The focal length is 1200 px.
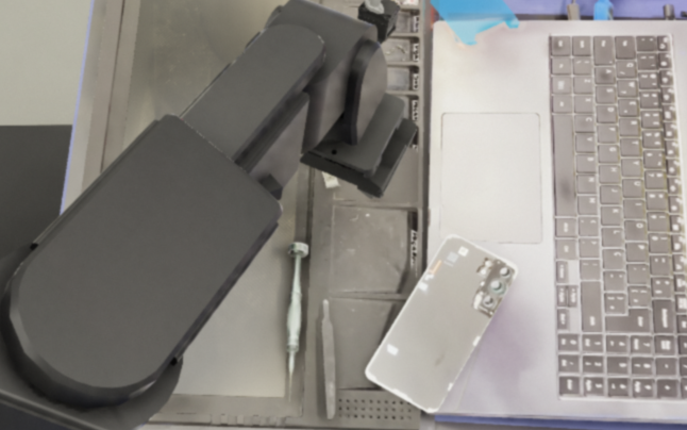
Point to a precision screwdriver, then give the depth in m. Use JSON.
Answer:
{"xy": [300, 248], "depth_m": 0.981}

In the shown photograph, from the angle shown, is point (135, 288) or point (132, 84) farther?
point (132, 84)

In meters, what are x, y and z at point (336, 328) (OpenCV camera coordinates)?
(-0.006, 0.091, 0.967)

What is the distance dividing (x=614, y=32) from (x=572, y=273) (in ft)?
0.76

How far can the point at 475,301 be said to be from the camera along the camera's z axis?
965mm

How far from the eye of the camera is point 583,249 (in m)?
0.98

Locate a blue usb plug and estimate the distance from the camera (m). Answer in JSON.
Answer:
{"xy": [600, 7], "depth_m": 1.072}

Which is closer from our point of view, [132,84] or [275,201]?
[275,201]

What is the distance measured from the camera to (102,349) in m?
0.53

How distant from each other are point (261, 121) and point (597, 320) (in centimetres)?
39.4

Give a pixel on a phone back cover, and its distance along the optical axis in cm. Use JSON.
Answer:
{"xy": [455, 310], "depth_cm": 96.4}

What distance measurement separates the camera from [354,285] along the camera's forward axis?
0.98 m

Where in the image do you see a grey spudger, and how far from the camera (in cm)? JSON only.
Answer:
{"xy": [328, 330], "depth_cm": 96.2}

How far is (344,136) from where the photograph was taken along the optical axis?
836mm

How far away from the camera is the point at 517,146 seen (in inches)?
40.16

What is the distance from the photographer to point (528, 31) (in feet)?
3.49

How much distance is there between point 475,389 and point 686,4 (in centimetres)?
42.4

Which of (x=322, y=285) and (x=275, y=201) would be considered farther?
(x=322, y=285)

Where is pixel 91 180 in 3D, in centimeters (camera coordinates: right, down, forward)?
(-21.3, -2.9, 101.9)

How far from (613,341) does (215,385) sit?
0.32 metres

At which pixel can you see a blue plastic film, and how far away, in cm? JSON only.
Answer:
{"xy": [459, 4], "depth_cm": 108.9}

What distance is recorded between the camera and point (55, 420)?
20.78 inches
